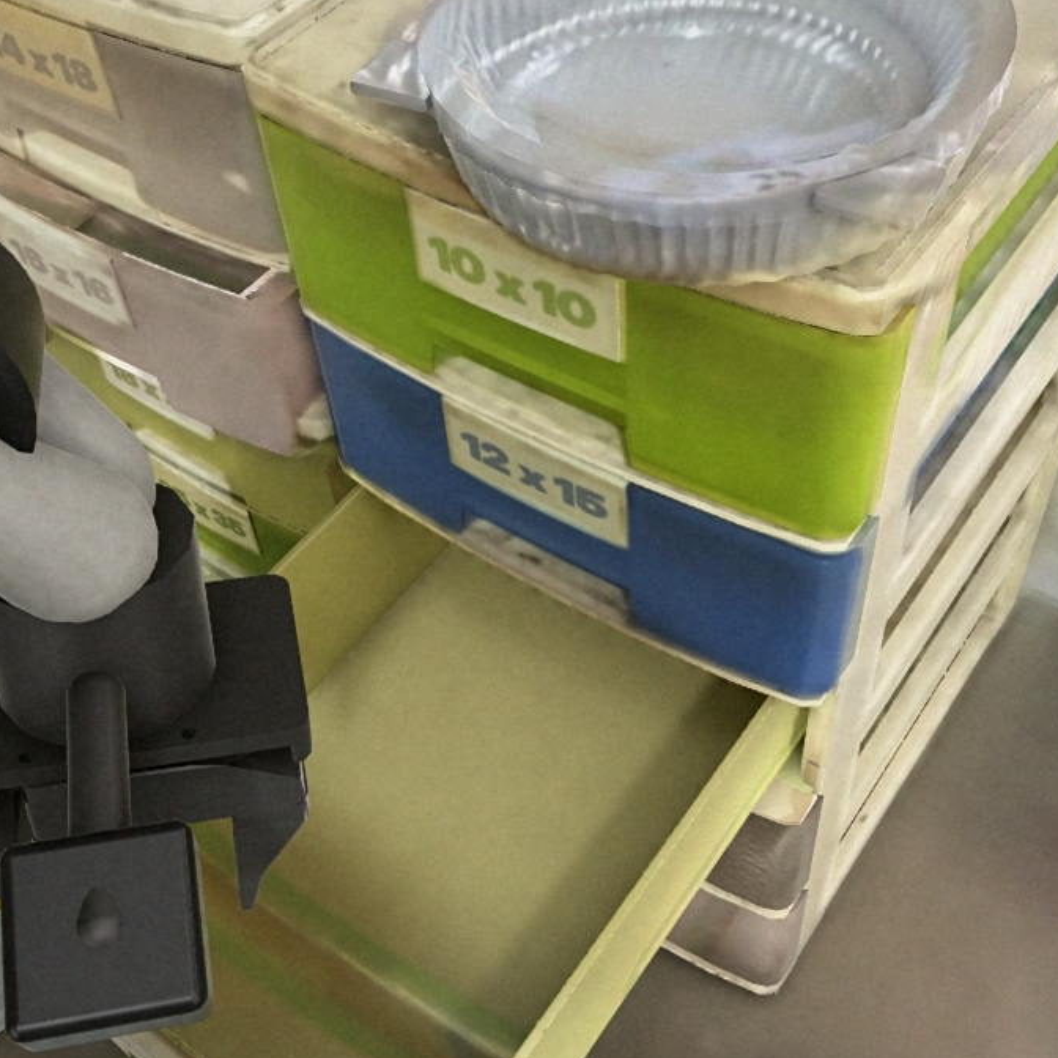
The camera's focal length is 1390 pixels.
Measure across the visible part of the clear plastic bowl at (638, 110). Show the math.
Physical size ≈ 16.0 cm
Endpoints: (417, 110), (994, 110)
Apparent size = 994 − 417 = 577 px
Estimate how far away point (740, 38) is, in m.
0.457
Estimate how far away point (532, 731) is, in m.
0.650
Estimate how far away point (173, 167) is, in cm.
58.5
